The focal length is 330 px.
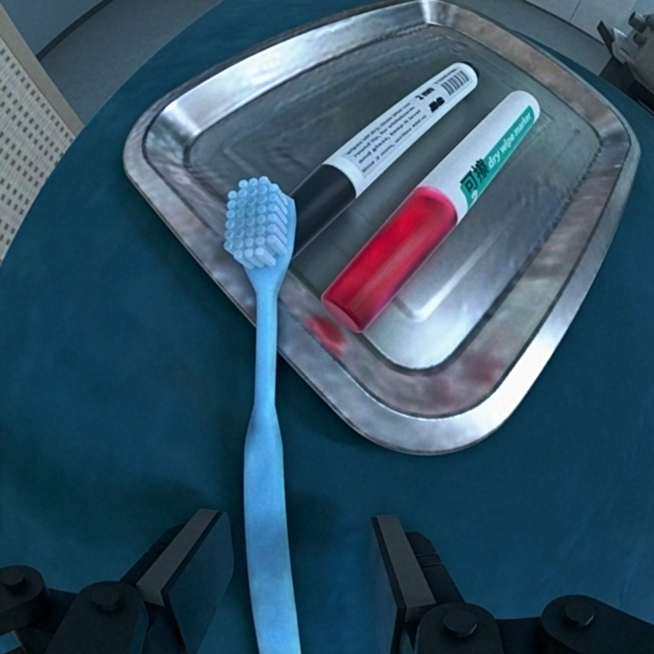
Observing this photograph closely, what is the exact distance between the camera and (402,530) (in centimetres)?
6.5

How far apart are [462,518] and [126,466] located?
11.8 centimetres

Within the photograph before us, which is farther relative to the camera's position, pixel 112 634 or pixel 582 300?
pixel 582 300

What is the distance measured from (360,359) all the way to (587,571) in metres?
0.14

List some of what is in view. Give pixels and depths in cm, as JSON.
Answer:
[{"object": "red capped marker", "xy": [498, 134], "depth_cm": 10.5}, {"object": "black marker", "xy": [360, 164], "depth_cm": 10.3}, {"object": "light blue toothbrush", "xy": [265, 209], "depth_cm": 7.9}]

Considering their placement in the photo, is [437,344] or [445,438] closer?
[445,438]

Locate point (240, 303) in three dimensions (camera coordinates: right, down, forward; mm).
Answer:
(-24, -7, 91)

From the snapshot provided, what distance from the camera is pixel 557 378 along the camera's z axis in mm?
105

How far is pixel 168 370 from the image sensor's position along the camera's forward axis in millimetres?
105

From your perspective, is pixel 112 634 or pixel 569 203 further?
pixel 569 203

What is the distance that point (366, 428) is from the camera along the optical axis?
8.4 centimetres

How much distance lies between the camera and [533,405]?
10.2cm

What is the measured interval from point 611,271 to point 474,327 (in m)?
0.09

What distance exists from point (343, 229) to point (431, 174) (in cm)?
3.7

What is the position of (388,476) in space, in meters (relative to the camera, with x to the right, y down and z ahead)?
(0.020, 0.048, 0.098)

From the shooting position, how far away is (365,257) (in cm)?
9.4

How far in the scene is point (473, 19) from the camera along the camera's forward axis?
146mm

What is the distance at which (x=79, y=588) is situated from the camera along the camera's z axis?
0.08m
